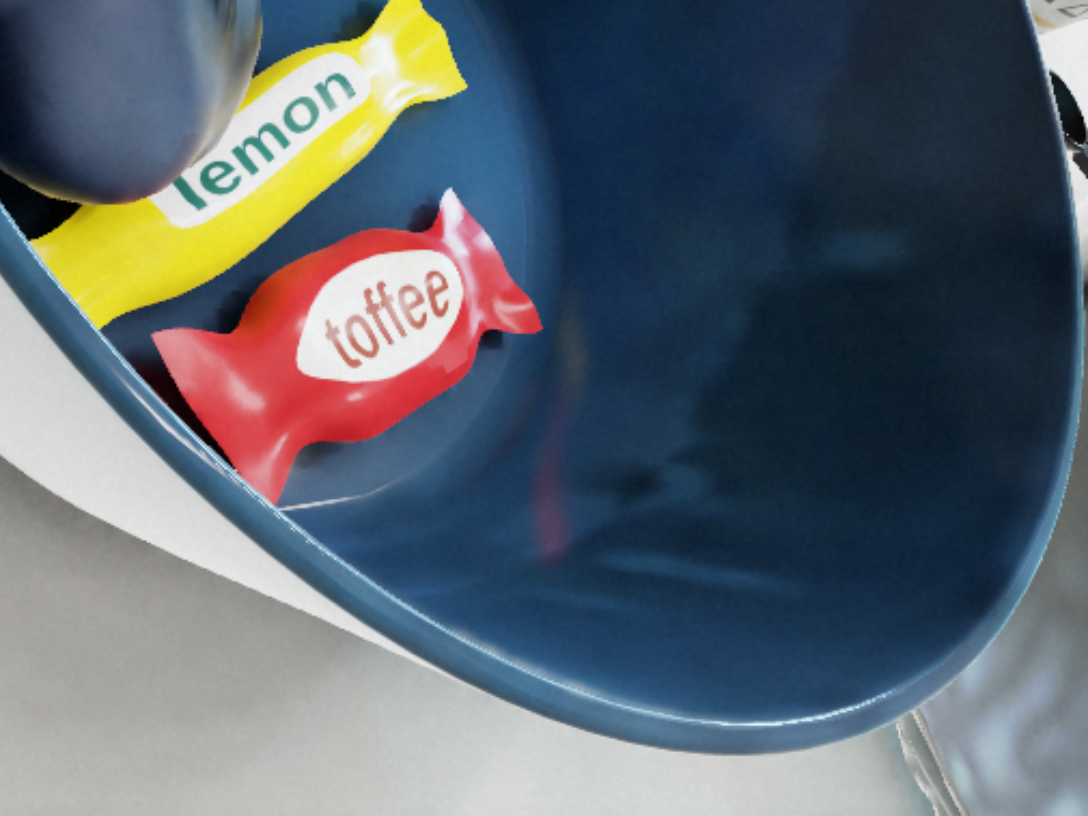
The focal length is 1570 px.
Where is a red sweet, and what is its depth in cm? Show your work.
Pixel: (257, 388)
Edges: (298, 258), (402, 418)
Span in the image = √((402 - 298)² + (418 - 258)²) = 191 px
Actual span ≈ 2.3 cm
Distance from the camera = focal length · actual span / span in the image = 1570 · 2.3 / 191 = 18.9 cm
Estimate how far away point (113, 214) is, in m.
0.172
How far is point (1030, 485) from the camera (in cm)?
17.2
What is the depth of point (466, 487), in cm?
20.0
